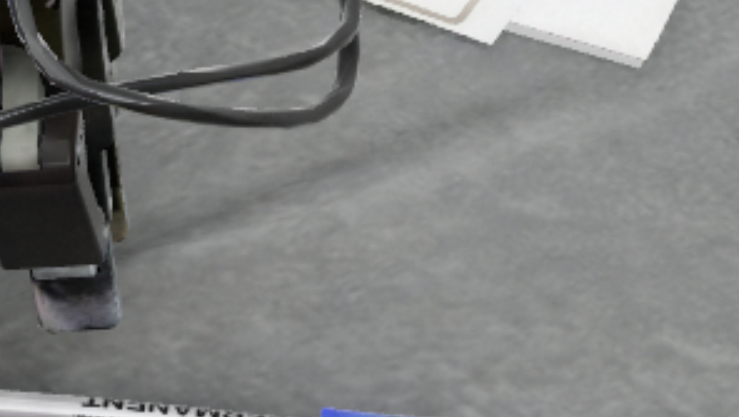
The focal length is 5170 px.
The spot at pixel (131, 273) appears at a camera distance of 5 ft.
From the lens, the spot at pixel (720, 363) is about 5 ft away.
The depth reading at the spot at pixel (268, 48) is 5 ft.
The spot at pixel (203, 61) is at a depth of 5 ft.
